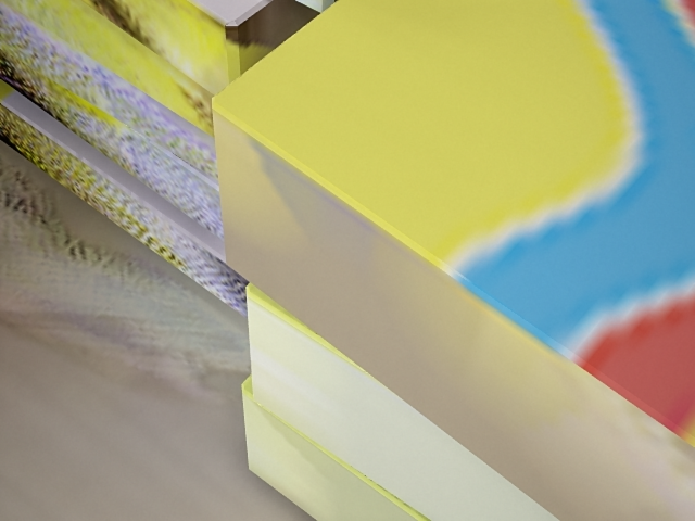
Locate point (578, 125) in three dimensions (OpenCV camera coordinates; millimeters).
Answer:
(47, -28, 210)

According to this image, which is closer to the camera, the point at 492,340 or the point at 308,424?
the point at 492,340

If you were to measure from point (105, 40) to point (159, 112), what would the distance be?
28 millimetres

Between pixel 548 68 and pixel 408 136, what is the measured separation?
3.7cm

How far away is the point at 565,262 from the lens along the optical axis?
0.190 m

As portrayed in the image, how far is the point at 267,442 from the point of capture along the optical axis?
12.57 inches

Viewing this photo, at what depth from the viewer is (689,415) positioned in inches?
6.85

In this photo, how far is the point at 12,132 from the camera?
1.239 feet

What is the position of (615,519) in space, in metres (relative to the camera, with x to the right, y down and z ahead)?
(0.054, 0.052, 0.206)

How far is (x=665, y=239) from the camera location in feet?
0.638

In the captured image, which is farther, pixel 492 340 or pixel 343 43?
pixel 343 43

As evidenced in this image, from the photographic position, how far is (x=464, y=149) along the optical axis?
0.672 feet

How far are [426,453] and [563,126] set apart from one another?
91mm

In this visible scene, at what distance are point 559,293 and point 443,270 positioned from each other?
0.021 metres

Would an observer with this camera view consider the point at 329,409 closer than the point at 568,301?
No

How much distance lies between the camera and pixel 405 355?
222 mm

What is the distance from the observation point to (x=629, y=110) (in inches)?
8.37
